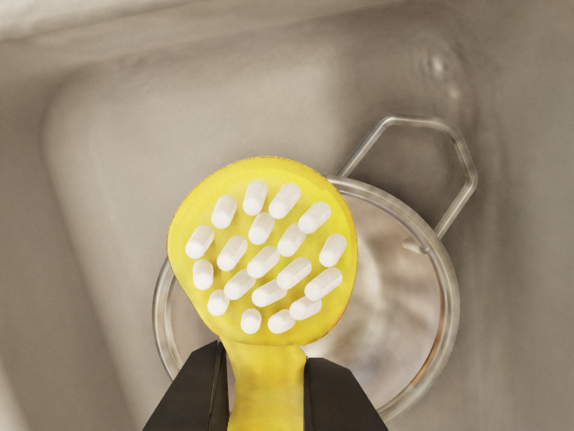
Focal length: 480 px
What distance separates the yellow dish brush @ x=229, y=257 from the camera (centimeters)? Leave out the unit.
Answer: 9.2
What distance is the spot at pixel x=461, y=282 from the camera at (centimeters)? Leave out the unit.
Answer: 18.3
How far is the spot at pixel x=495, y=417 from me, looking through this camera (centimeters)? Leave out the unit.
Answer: 19.7
